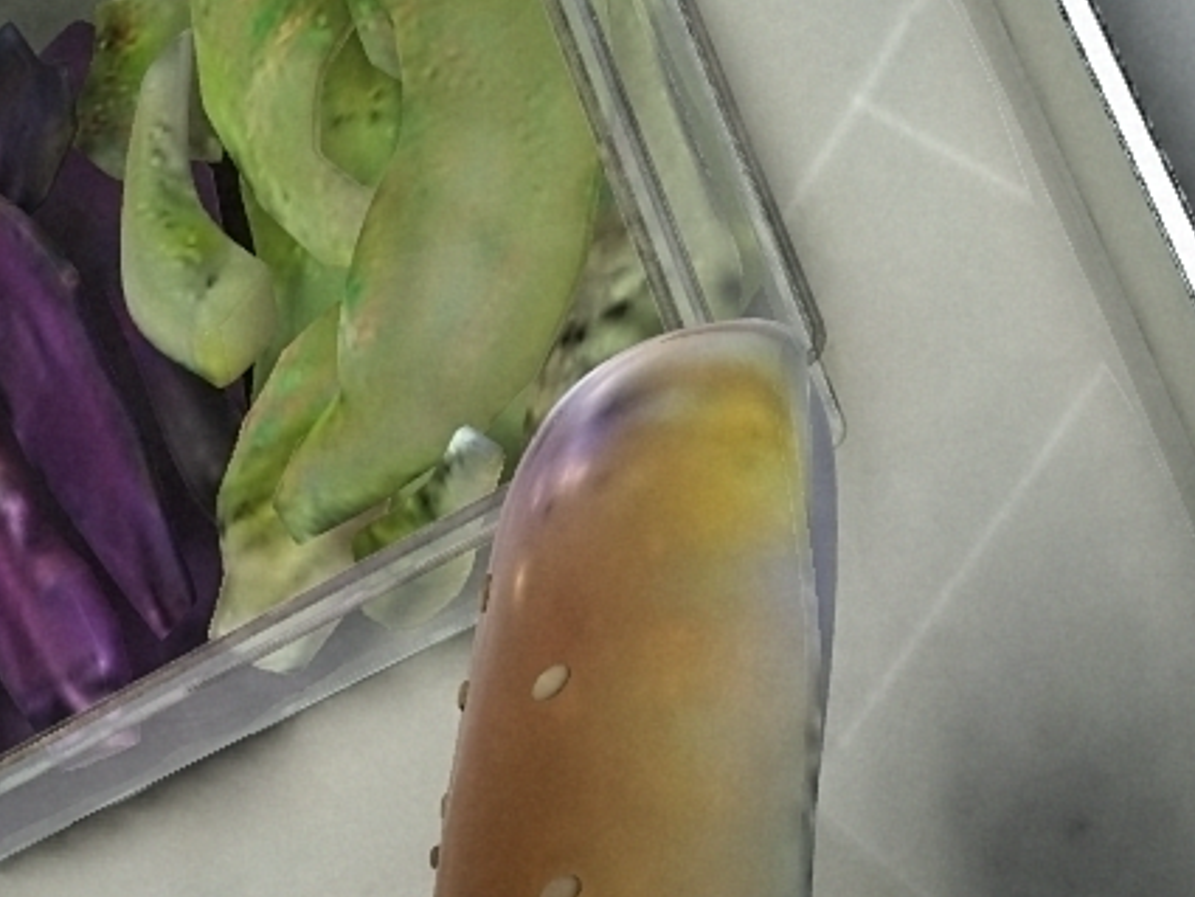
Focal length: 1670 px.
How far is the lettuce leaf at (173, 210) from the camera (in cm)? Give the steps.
Actual span ~ 4.6 cm
Edge pixels: (137, 97), (229, 384)
Span in the image = sqrt((229 - 137)**2 + (384 - 97)**2) = 301 px
Depth = focal length * actual span / span in the image = 1670 * 4.6 / 301 = 25.5 cm
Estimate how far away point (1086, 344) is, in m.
0.19
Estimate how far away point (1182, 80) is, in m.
0.19
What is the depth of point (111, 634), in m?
0.24
